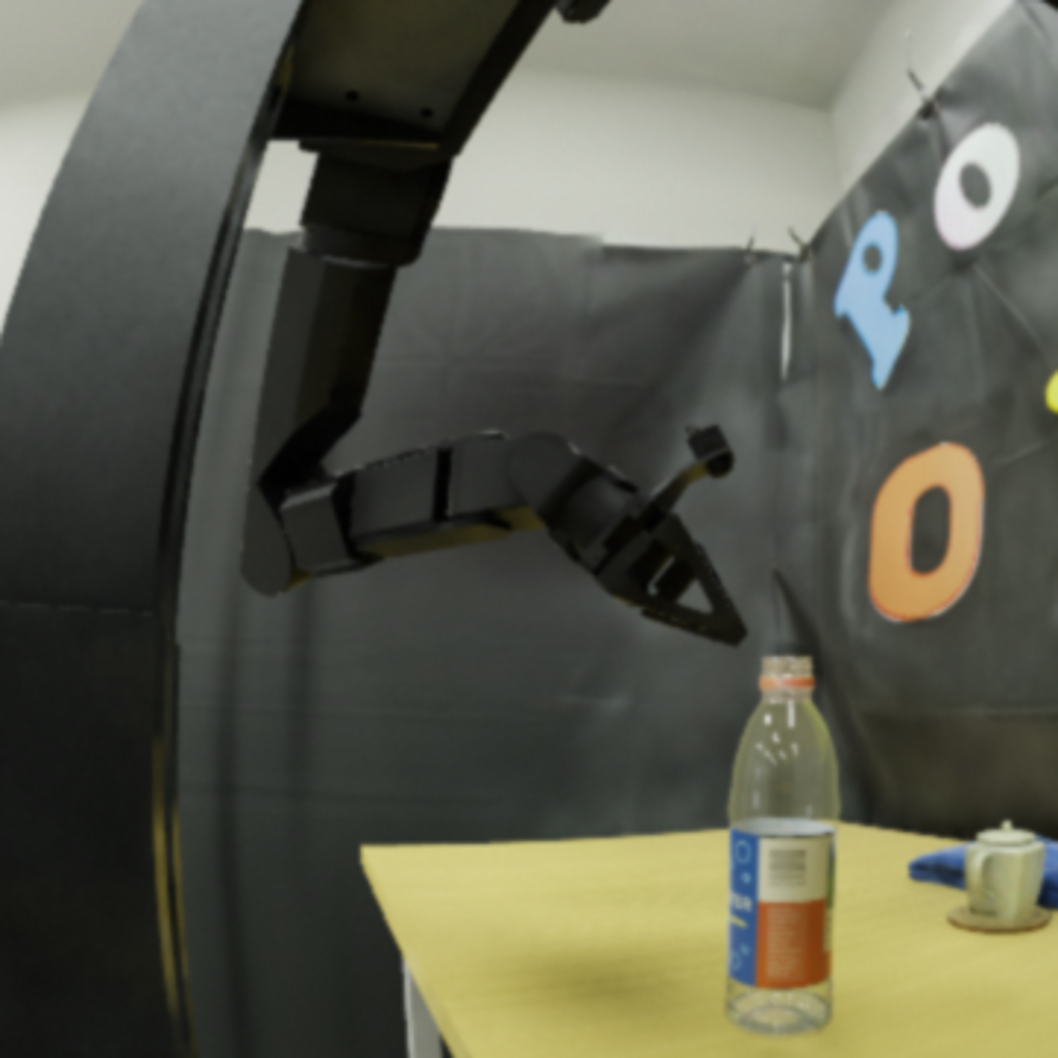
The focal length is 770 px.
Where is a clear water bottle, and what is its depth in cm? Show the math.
Location: (798, 822)
Opposite edges: (729, 847), (834, 849)
Size in pixels = √((834 - 729)² + (849 - 847)²) = 105 px
True size ≈ 5.8 cm
Distance from the camera = focal length · true size / size in pixels = 770 · 5.8 / 105 = 42.5 cm
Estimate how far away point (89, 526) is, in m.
0.19
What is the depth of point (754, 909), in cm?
39.6
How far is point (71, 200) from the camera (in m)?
0.19
